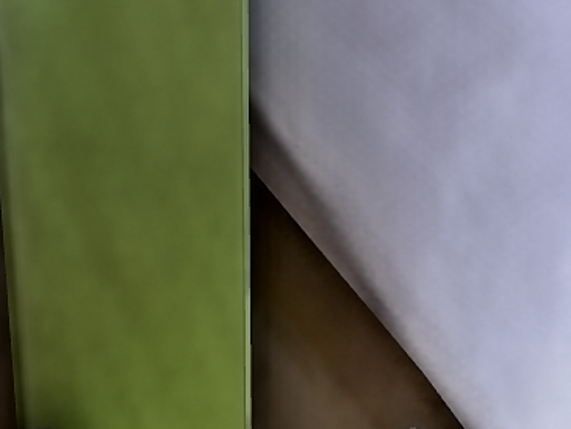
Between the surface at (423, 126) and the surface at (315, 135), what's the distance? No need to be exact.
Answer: about 1 cm
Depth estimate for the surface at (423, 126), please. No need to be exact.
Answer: about 9 cm
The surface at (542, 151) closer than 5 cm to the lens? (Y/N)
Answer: N
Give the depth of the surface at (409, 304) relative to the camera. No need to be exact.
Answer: about 9 cm
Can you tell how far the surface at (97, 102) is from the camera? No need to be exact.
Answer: about 9 cm
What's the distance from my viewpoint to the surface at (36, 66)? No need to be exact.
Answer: about 9 cm
